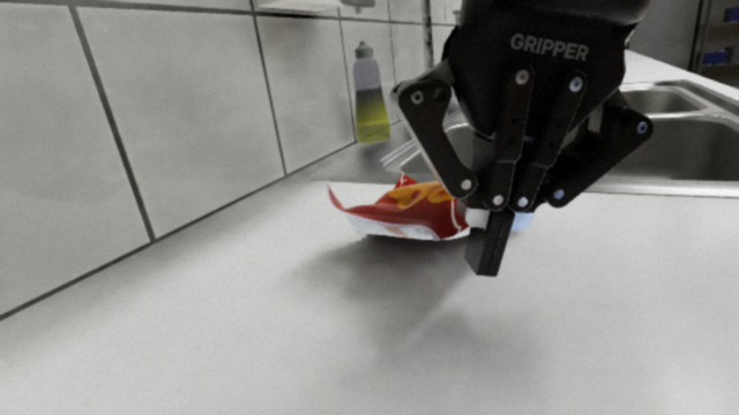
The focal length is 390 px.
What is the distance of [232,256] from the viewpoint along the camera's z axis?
1.052 ft

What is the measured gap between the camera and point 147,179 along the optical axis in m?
0.353

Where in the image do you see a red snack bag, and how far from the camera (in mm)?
[417,218], 234 mm

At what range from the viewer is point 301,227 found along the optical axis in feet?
1.185

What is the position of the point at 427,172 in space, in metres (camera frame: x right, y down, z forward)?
(0.096, -0.058, 0.645)

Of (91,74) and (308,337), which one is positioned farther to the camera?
(91,74)

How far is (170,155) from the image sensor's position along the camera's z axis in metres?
0.373

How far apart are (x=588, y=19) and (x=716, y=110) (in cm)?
68.3

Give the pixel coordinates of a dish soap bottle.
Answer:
[370, 104]

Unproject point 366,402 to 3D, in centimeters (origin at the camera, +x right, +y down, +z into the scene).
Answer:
(-0.1, 8.5, 16.9)

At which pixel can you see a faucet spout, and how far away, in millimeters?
[425,21], 755 millimeters

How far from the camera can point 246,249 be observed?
0.330m

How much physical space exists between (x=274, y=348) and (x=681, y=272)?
0.240 meters

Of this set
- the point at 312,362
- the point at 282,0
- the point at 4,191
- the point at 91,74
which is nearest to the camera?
the point at 312,362

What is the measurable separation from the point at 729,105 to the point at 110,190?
865 mm

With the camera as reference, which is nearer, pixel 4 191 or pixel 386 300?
pixel 386 300

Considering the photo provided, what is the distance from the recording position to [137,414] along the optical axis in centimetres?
17.8

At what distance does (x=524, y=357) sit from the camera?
18.3 centimetres

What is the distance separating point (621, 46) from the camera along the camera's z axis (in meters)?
0.171

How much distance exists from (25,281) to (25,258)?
0.055 feet
